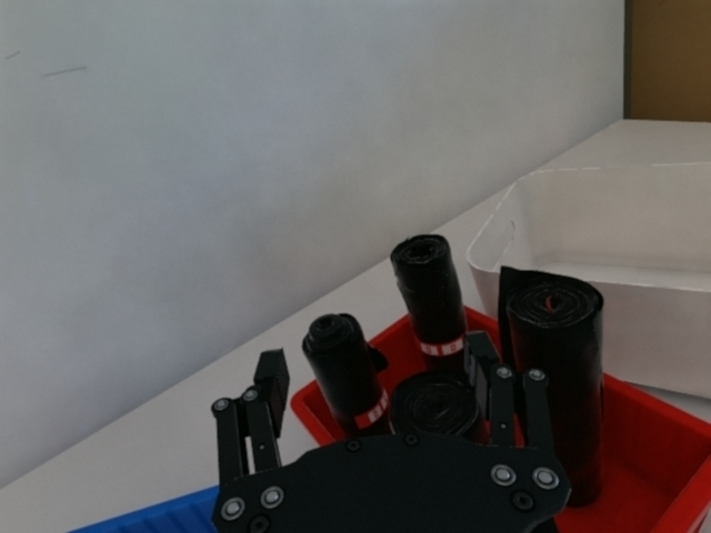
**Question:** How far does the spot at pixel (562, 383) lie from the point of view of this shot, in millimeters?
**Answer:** About 236 mm from the camera.

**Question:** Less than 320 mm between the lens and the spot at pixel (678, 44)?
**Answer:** No

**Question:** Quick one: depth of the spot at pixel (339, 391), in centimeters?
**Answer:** I'd say 28.9 cm.

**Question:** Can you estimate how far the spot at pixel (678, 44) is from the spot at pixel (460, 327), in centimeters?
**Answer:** Approximately 71.8 cm.

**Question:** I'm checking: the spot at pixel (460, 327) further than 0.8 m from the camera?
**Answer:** No

